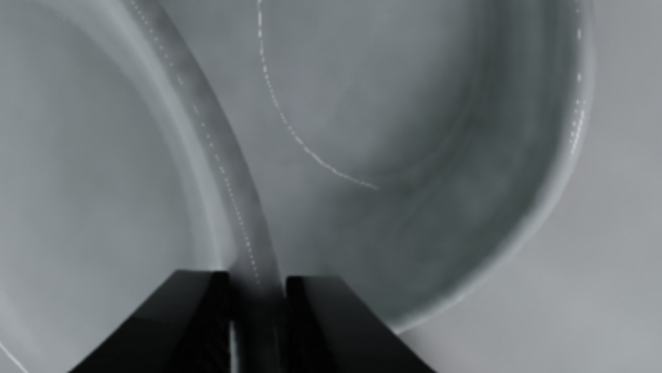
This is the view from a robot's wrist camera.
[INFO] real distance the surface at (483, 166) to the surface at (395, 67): 3.5 cm.
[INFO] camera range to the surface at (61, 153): 12.7 cm.
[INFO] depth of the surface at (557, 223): 20.9 cm.
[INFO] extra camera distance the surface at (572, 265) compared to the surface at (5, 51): 8.4 cm.
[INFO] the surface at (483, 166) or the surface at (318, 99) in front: The surface at (483, 166).
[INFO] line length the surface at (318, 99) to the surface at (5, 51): 8.5 cm.
